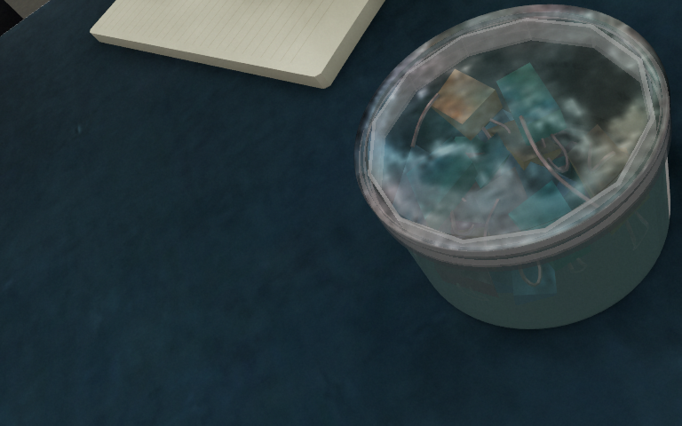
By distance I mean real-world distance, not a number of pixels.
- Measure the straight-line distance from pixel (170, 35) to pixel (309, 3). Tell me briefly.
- Roughly 114 mm.
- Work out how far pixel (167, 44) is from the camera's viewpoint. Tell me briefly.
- Pixel (167, 44) sits about 446 mm away.
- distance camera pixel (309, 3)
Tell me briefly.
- Maybe 398 mm.
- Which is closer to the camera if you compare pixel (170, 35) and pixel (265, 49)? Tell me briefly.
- Should be pixel (265, 49).
